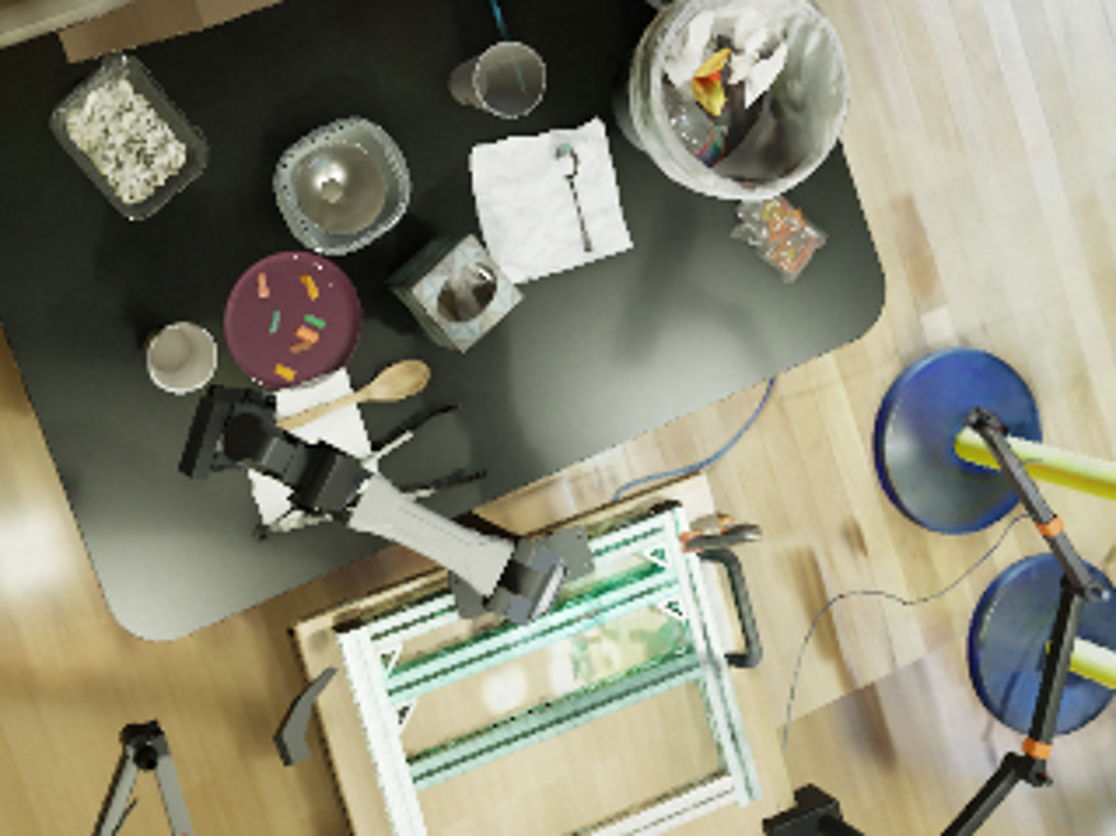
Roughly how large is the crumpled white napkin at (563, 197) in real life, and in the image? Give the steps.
Actual span ≈ 20.1 cm
Edges: (480, 217), (615, 186)
Span in the image = √((615 − 480)² + (217 − 186)²) = 139 px
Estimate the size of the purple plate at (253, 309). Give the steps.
Actual span ≈ 18.5 cm
Edges: (292, 251), (292, 390)
Span in the image = 390 − 251 = 139 px
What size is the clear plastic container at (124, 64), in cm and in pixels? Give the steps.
Actual span ≈ 18.8 cm
Edges: (81, 81), (178, 192)
Span in the image = √((178 − 81)² + (192 − 81)²) = 147 px
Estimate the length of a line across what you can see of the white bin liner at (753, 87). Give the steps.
Actual span ≈ 29.0 cm
Edges: (630, 87), (849, 87)
Span in the image = 849 − 630 = 219 px
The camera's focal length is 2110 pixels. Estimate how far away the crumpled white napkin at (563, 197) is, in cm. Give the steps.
Distance = focal length × actual span ÷ span in the image = 2110 × 20.1 ÷ 139 = 305.1 cm
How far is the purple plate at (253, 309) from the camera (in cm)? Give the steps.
Distance = focal length × actual span ÷ span in the image = 2110 × 18.5 ÷ 139 = 280.8 cm
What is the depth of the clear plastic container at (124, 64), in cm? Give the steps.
Distance = focal length × actual span ÷ span in the image = 2110 × 18.8 ÷ 147 = 269.9 cm
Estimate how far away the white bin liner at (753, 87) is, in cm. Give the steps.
Distance = focal length × actual span ÷ span in the image = 2110 × 29.0 ÷ 219 = 279.4 cm
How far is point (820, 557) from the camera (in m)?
3.87
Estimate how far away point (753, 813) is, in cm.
297.2
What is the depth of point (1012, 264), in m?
4.00
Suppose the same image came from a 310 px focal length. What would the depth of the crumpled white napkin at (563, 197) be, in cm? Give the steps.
Distance = focal length × actual span ÷ span in the image = 310 × 20.1 ÷ 139 = 44.8 cm
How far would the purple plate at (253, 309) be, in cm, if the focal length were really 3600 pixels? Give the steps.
Distance = focal length × actual span ÷ span in the image = 3600 × 18.5 ÷ 139 = 479.1 cm
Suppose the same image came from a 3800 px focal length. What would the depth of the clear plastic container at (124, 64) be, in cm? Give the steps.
Distance = focal length × actual span ÷ span in the image = 3800 × 18.8 ÷ 147 = 486.0 cm
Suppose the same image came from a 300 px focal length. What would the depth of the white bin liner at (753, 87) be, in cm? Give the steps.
Distance = focal length × actual span ÷ span in the image = 300 × 29.0 ÷ 219 = 39.7 cm
